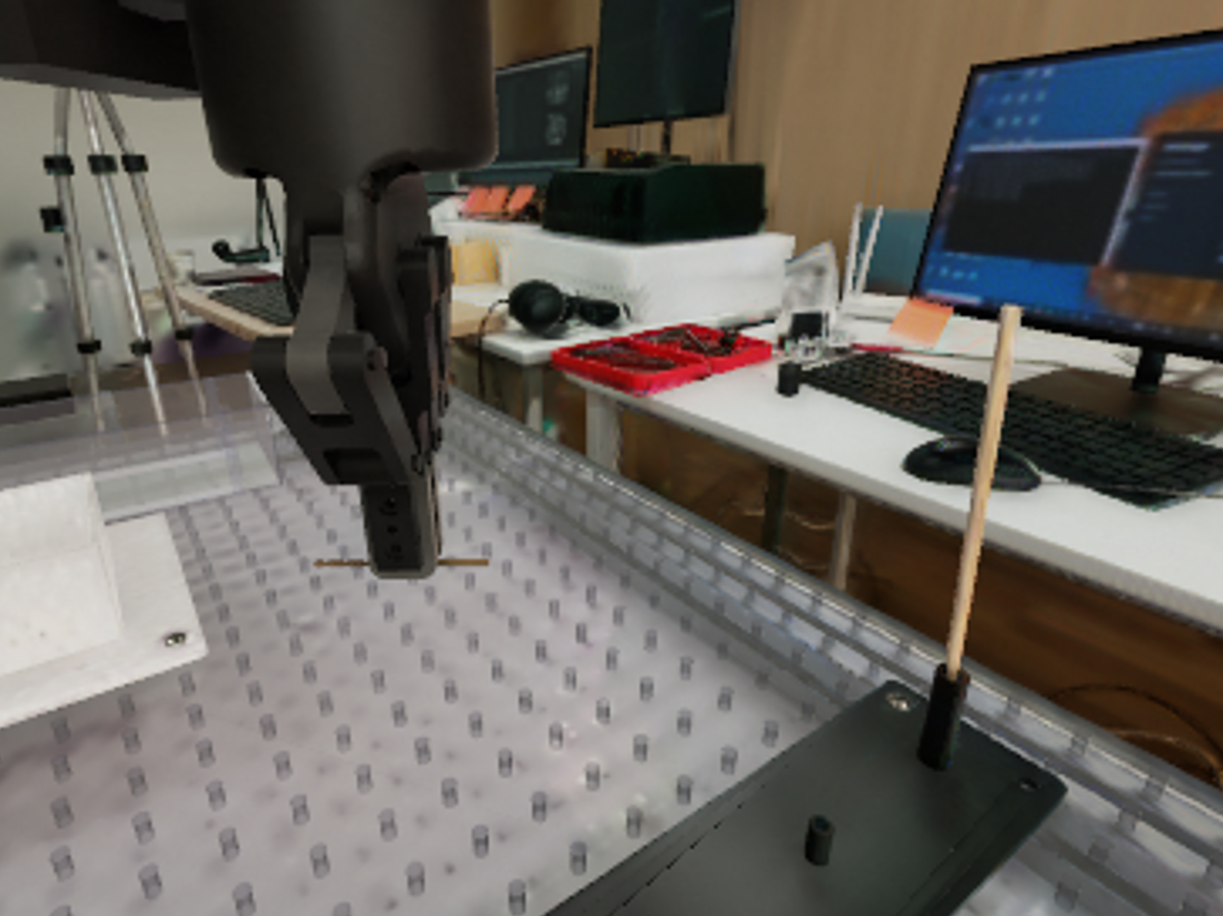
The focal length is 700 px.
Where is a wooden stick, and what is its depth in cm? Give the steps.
Position in the image: (971, 540)
Edges: (950, 678), (1012, 307)
Apparent size = √((1012 - 950)² + (678 - 307)²) = 376 px
True size ≈ 13.4 cm
Depth = focal length × true size / apparent size = 700 × 13.4 / 376 = 24.9 cm
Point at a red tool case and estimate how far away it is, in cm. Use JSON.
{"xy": [648, 355], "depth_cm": 106.0}
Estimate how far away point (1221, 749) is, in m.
1.221
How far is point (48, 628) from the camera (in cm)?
32.8
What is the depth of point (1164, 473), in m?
0.622
